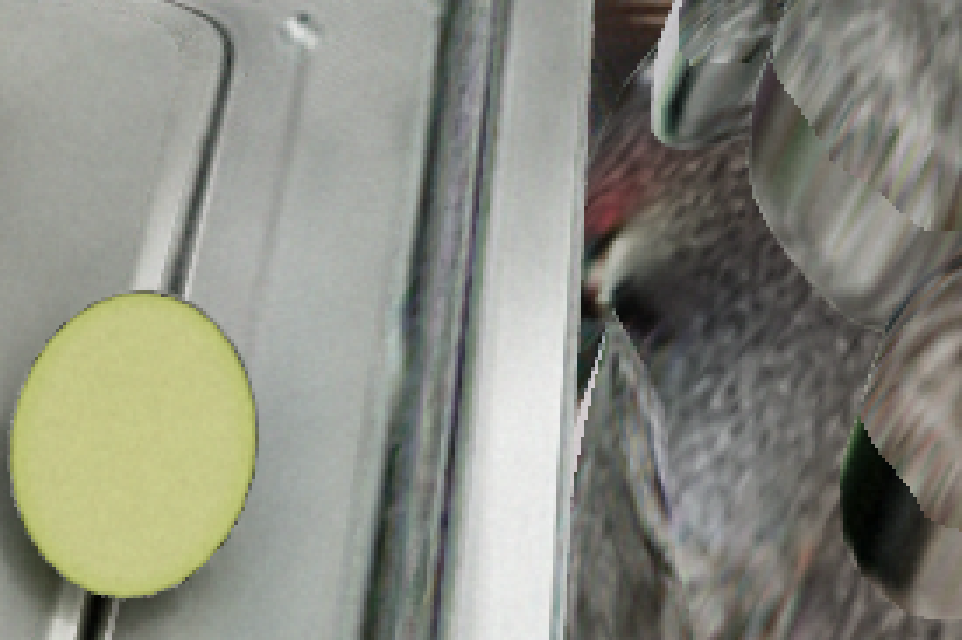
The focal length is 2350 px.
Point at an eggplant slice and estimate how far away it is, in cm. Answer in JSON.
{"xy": [169, 442], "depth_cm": 26.1}
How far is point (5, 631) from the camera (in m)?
0.249
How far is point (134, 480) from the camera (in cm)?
25.6
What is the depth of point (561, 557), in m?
0.241
